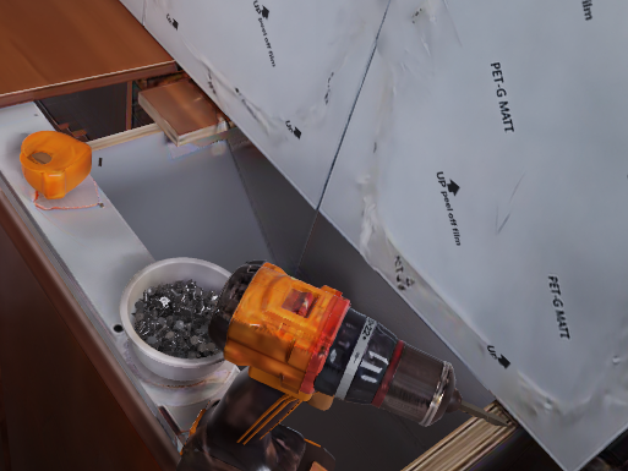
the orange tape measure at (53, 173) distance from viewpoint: 72.8 centimeters
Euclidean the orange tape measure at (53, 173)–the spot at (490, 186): 42.0 centimeters
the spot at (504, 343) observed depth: 66.6 centimeters
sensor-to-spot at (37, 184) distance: 74.4 centimeters
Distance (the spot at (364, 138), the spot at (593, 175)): 24.0 centimeters
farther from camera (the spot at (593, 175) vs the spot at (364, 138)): The spot at (364, 138)
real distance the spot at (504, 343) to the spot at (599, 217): 16.8 centimeters
